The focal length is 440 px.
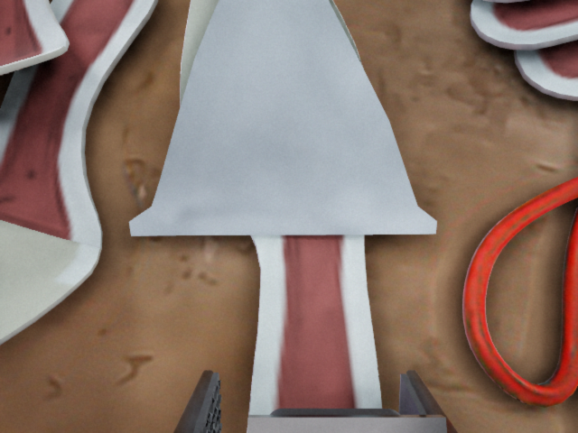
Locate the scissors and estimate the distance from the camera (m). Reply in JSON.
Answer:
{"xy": [565, 372], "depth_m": 0.180}

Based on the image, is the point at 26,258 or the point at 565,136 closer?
the point at 26,258

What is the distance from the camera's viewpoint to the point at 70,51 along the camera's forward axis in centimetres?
22.1

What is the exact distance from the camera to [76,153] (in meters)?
0.210

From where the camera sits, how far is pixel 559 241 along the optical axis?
0.203m

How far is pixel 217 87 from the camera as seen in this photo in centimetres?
17.9

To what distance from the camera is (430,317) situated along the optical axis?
0.196 metres

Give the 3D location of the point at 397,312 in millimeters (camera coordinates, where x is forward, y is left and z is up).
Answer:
(197, -49, -43)

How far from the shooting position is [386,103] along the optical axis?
0.224m

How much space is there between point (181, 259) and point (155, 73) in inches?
4.02

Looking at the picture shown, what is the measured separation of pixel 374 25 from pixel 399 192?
104 mm

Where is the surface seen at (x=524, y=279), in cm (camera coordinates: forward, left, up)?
(19.9, -10.8, -2.9)

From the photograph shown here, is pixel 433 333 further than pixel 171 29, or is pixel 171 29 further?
pixel 171 29

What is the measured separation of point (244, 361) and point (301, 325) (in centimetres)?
3.3

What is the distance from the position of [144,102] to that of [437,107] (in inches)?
5.97

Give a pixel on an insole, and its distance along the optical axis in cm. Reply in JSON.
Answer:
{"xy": [312, 303], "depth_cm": 18.5}

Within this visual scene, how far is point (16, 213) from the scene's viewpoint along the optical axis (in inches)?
8.17

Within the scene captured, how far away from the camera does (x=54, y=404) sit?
7.47 inches

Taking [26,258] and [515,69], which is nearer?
[26,258]
